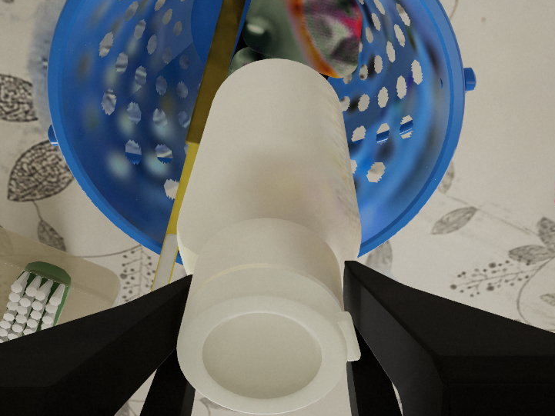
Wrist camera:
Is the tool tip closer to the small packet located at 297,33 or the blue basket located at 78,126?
the blue basket
